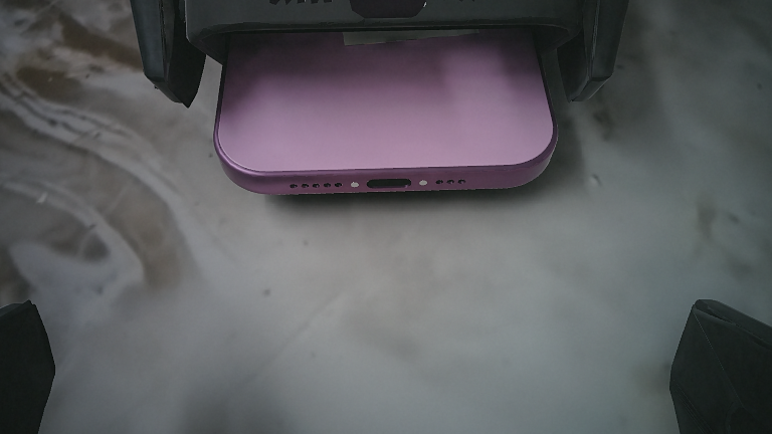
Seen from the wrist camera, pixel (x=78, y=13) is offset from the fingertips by 8 cm left.
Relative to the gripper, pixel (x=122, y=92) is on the left.
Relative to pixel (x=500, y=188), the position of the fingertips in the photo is lower.
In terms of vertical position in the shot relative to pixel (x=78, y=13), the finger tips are further down.
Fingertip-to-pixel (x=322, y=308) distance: 4 cm.
